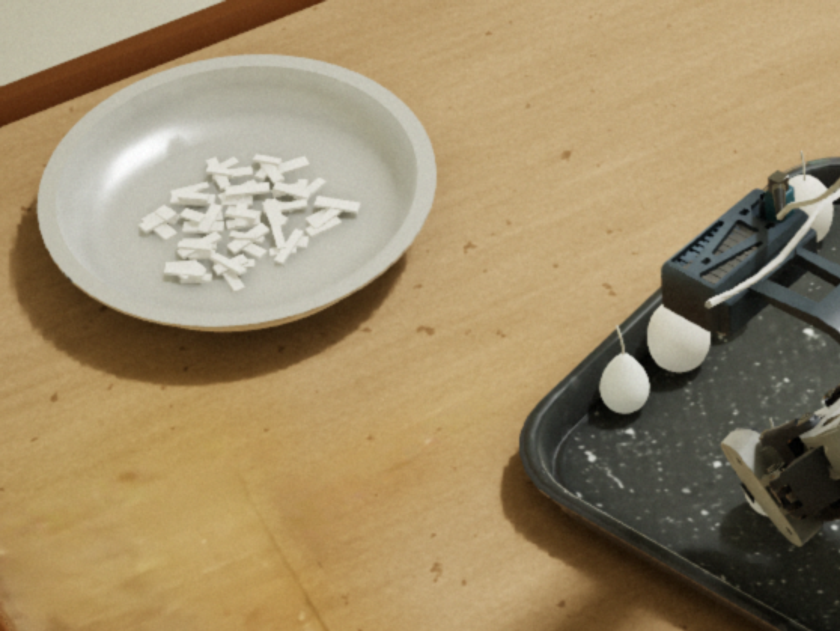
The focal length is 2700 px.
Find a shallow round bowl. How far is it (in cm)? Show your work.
Location: (146, 133)
Edge pixels: (38, 192), (435, 192)
Size in pixels = 435 − 38 = 397 px
Physical size ≈ 21.1 cm
Depth = focal length × physical size / size in pixels = 2700 × 21.1 / 397 = 143.5 cm
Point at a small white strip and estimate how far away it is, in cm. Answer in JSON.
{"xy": [321, 222], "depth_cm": 144.1}
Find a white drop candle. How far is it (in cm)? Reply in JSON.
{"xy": [616, 386], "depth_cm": 133.1}
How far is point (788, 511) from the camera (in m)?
1.20
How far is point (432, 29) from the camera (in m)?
1.56
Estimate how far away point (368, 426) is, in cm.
135.4
